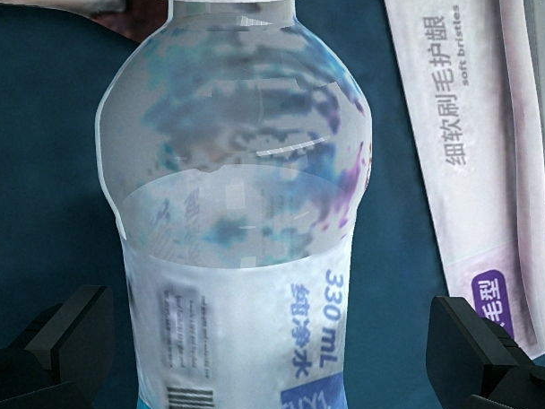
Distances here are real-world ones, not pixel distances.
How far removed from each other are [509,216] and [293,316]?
4.61 inches

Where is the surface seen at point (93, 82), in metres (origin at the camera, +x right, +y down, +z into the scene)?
(-0.044, -0.030, 0.147)

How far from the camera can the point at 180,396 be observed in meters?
0.14

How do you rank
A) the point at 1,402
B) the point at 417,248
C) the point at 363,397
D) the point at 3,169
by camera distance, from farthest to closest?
the point at 363,397 → the point at 417,248 → the point at 3,169 → the point at 1,402

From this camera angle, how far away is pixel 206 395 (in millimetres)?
132

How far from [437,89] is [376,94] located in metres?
0.02

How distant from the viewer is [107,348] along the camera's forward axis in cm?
14.4

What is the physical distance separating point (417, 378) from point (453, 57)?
127 millimetres

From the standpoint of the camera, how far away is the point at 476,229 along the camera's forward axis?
0.21m

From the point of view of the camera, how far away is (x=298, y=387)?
0.14 m

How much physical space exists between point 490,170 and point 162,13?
11.9 centimetres

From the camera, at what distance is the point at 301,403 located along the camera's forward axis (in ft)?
0.45

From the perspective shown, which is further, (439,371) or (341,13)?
(341,13)

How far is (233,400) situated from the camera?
0.433ft

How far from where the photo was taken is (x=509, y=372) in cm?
10.6

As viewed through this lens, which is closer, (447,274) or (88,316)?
(88,316)

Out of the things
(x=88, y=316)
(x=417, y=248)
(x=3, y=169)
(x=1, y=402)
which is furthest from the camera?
(x=417, y=248)

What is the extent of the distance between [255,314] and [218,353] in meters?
0.01

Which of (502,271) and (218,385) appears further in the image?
(502,271)

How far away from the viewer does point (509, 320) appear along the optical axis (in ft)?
0.77

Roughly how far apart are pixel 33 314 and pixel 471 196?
14.3cm

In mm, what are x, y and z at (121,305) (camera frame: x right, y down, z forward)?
(-45, 30, 176)

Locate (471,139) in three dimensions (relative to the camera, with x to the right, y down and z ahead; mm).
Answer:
(64, -21, 190)
